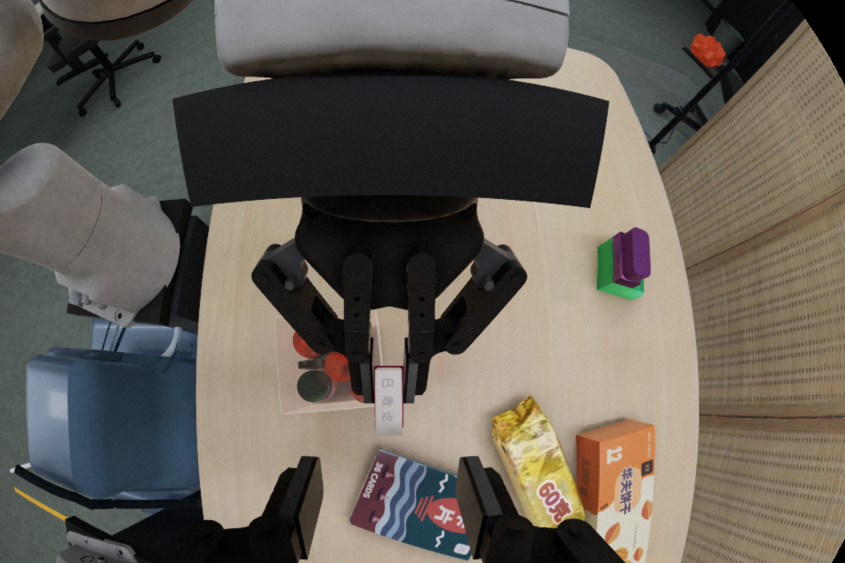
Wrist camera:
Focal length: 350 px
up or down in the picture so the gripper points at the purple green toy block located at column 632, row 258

The gripper, to aim squarely at the purple green toy block located at column 632, row 258, must move in the image up.

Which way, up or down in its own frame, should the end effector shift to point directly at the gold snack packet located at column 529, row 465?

To aim directly at the gold snack packet located at column 529, row 465, the end effector must shift, in its own frame, down.

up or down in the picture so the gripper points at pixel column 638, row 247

The gripper, to aim squarely at pixel column 638, row 247, must move in the image up.

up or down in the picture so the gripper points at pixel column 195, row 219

The gripper, to aim squarely at pixel column 195, row 219, must move in the image up.

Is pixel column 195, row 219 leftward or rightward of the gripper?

With the gripper as reference, pixel column 195, row 219 sits to the left.

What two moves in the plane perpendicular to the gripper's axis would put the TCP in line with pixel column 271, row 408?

The in-plane displacement from the gripper axis to pixel column 271, row 408 amounts to 133 mm left and 90 mm down.

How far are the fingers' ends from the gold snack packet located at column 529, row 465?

From the end effector fingertips to the gold snack packet located at column 529, row 465 it is 256 mm.

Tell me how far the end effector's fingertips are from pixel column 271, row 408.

The separation between the fingertips and pixel column 271, row 408 measures 284 mm.

